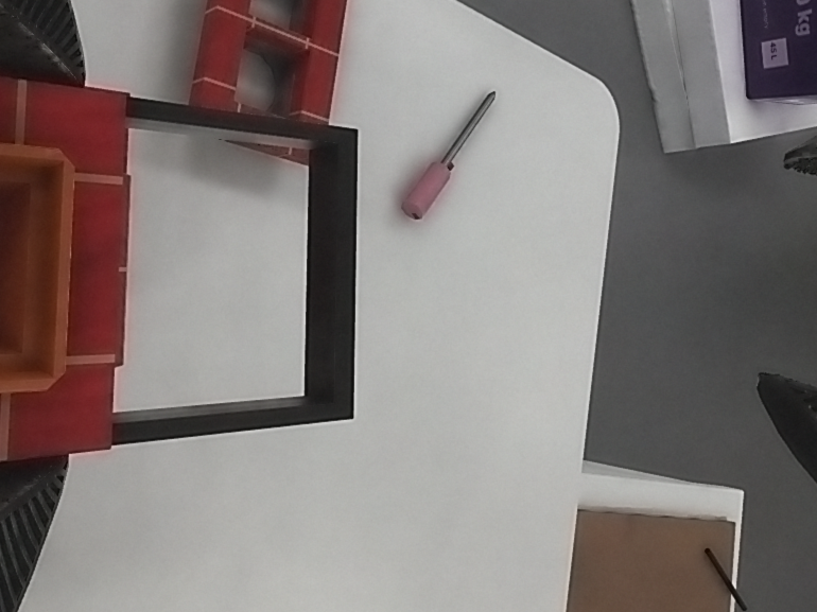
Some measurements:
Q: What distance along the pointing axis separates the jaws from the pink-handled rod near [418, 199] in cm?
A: 35.5
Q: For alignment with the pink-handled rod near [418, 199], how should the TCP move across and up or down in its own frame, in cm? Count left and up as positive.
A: -5.3, 4.6
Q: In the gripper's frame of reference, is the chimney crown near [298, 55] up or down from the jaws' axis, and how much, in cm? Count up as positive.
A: 12.6
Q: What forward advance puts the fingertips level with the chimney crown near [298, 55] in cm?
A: 28.6
